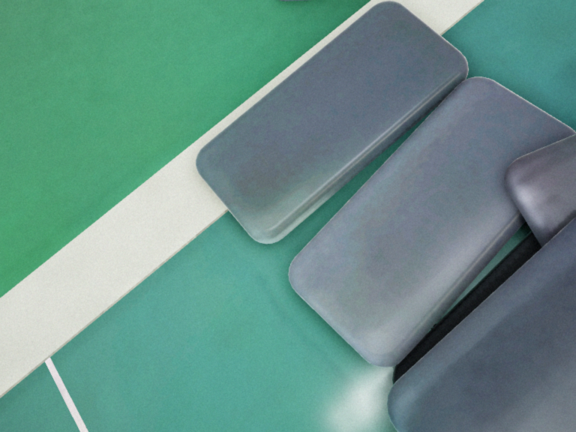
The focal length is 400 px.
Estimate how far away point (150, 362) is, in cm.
16.2
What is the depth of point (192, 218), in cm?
17.5
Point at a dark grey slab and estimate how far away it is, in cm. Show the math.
Location: (406, 259)
Edges: (331, 326), (538, 108)
Size in pixels = √((538 − 331)² + (326 − 108)²) = 301 px
Real size ≈ 11.7 cm
Depth = focal length × real size ÷ size in pixels = 400 × 11.7 ÷ 301 = 15.5 cm
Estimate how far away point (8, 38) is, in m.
0.23
